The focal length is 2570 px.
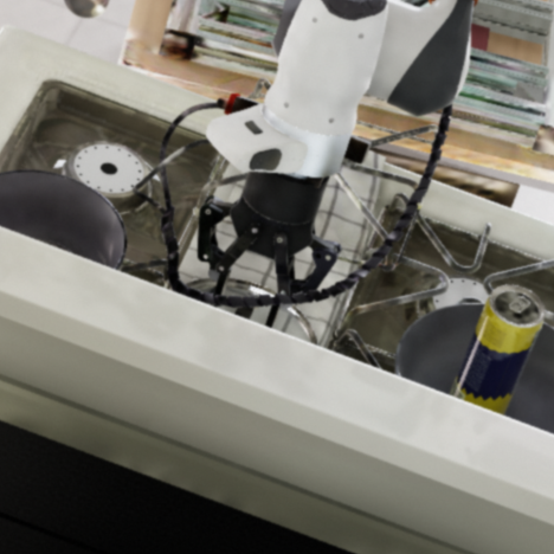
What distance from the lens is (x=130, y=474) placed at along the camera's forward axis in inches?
89.46

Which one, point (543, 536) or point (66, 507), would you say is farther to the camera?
point (66, 507)

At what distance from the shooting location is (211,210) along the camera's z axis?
8.033 ft

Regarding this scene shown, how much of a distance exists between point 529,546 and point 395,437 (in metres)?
0.171

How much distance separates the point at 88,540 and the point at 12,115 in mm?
547

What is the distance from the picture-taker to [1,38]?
275.6 centimetres

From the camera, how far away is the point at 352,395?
213.0cm

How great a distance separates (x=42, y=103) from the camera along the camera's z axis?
8.936 feet

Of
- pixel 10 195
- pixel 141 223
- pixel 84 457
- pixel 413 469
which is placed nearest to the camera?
pixel 413 469

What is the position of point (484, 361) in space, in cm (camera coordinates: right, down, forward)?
(19.4, 7.9, 240.2)

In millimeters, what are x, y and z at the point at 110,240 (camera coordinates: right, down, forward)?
(-160, -35, 2467)

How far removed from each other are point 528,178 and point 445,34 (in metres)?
0.753

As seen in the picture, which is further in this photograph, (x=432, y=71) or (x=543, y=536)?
(x=432, y=71)

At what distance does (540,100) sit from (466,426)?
3.511ft

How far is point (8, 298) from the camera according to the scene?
2128mm

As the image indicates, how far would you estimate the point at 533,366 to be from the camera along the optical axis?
2.535 metres

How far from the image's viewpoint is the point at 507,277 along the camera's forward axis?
8.654 feet
